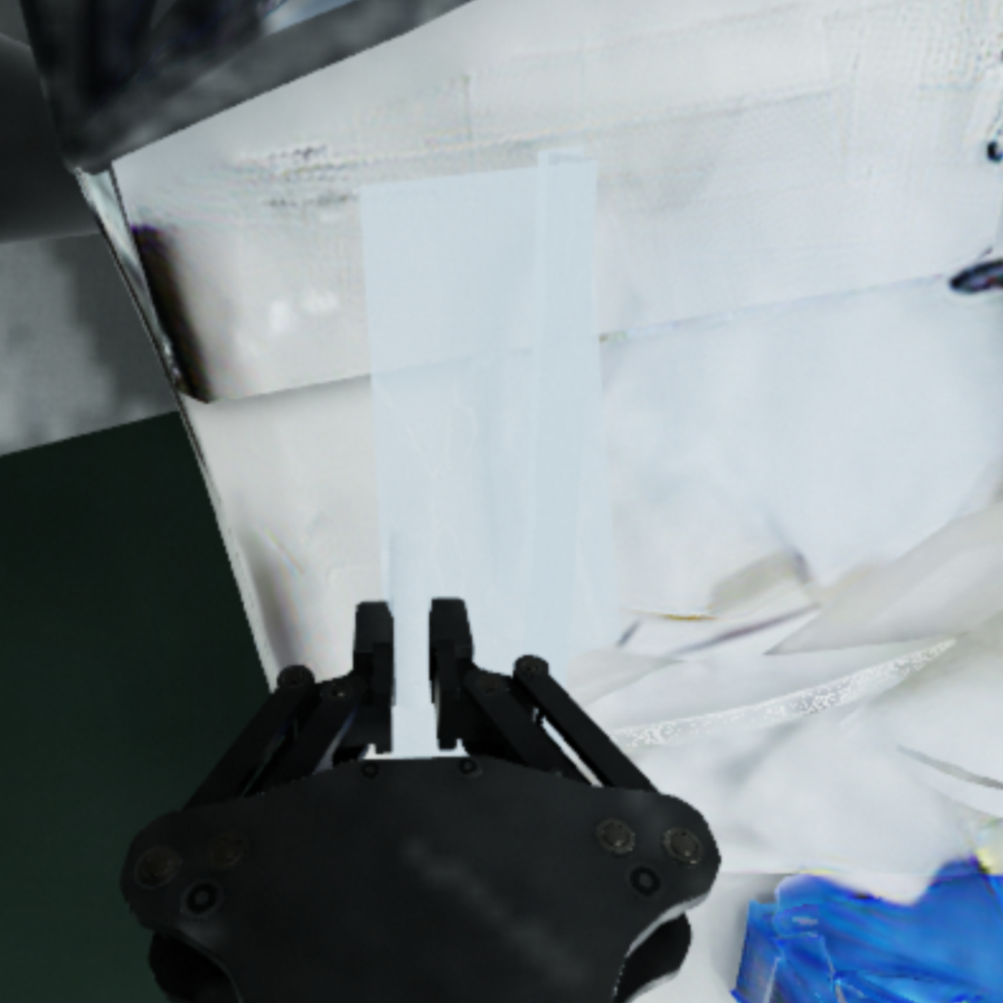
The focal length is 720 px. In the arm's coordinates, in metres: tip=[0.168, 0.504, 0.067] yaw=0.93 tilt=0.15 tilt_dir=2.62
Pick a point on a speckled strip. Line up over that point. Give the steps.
Speckled strip: at (831, 689)
Going straight down, the gripper lands at: (406, 451)
Gap right in the picture ≈ 0.186 m
Gap up in the picture ≈ -0.114 m
Picture right, in the arm's axes = (cos(yaw), sin(yaw)) = (cos(0.93), sin(0.93)) = (0.598, 0.802)
Picture up, in the arm's axes = (-sin(yaw), cos(yaw)) = (-0.802, 0.598)
Move = gap right × picture right + gap up × picture up = 0.186 × (0.598, 0.802) + (-0.114) × (-0.802, 0.598) = (0.203, 0.081) m
Goal = tip + move = (0.168, 0.504) + (0.203, 0.081) = (0.371, 0.585) m
Length of the move = √(0.203² + 0.081²) = 0.219 m
Lined up before the move (within 0.02 m)? 0.219 ≥ 0.02, so no
